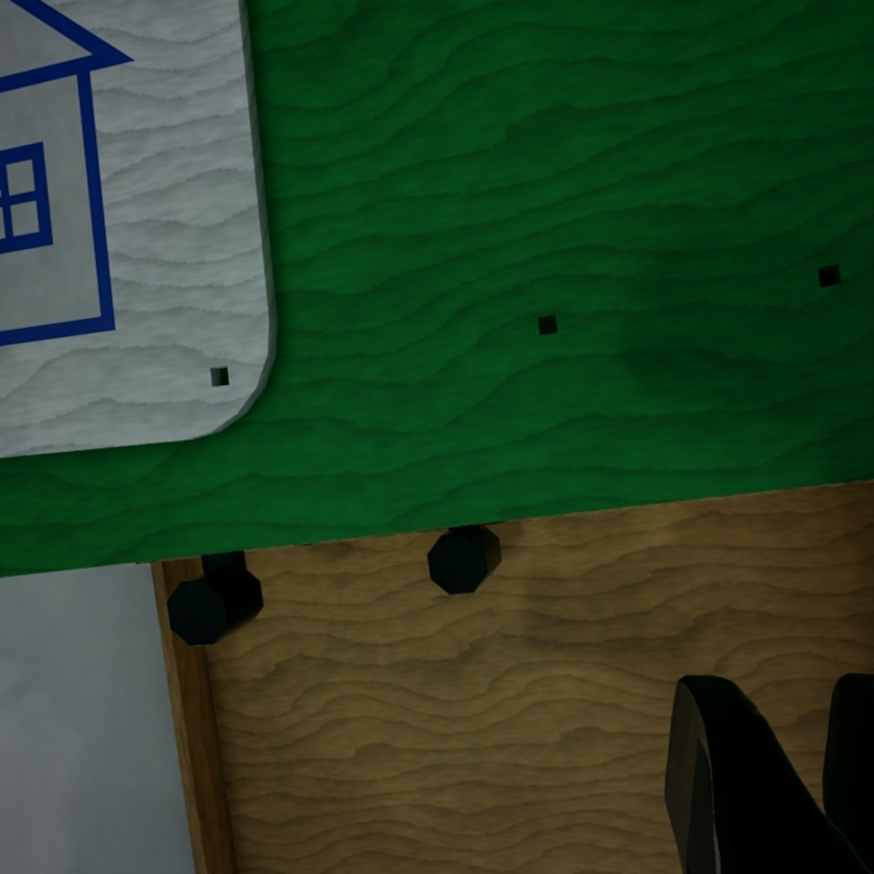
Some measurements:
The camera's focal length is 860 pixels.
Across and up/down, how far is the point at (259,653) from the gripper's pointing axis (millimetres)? Left by 101 millimeters and down by 67 millimeters
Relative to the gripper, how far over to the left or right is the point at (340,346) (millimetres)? Left by 62 millimeters
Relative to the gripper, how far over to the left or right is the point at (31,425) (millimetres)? Left by 125 millimeters
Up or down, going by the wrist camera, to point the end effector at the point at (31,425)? Up
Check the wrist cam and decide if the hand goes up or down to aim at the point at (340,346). Up
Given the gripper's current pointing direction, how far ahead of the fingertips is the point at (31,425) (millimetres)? ~61 millimeters
